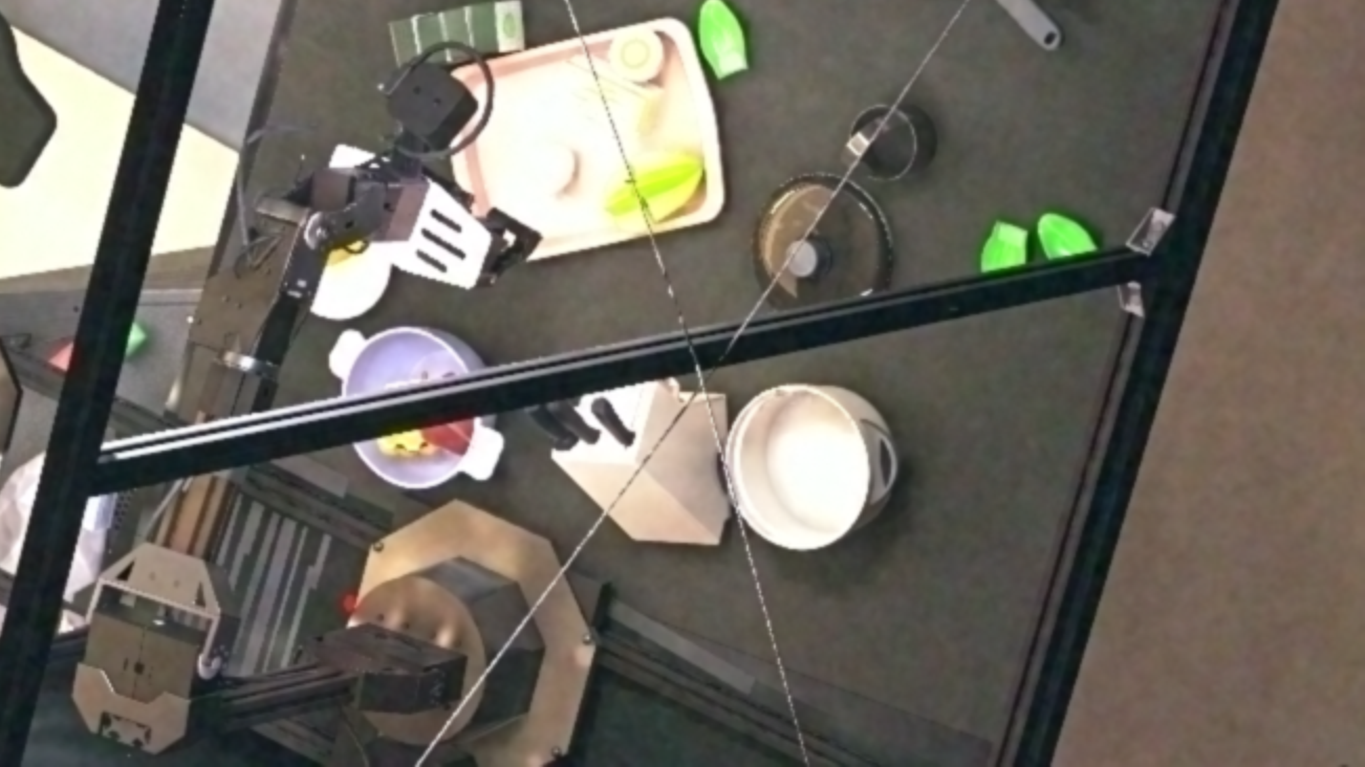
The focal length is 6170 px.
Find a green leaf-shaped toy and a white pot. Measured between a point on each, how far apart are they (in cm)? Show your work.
Green leaf-shaped toy: pixel (722, 42), depth ~ 442.4 cm
White pot: pixel (829, 468), depth ~ 440.5 cm
Gap in the image plane ~ 31.4 cm
Depth gap = 442.4 - 440.5 = 1.9 cm
Distance = sqrt(gap in the image plane**2 + depth gap**2) = sqrt(31.4**2 + 1.9**2) = 31.5 cm
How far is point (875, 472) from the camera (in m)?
4.330
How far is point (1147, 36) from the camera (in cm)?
424.9
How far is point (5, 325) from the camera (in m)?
5.022
